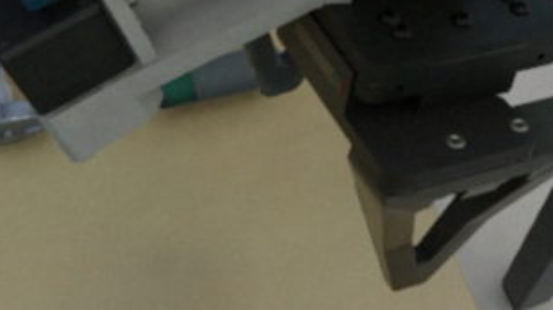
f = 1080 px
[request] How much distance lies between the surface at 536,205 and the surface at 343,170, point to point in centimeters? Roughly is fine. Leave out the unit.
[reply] 82
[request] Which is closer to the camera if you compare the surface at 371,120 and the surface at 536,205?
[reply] surface at 371,120
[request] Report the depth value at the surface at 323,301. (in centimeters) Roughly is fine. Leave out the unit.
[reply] 52
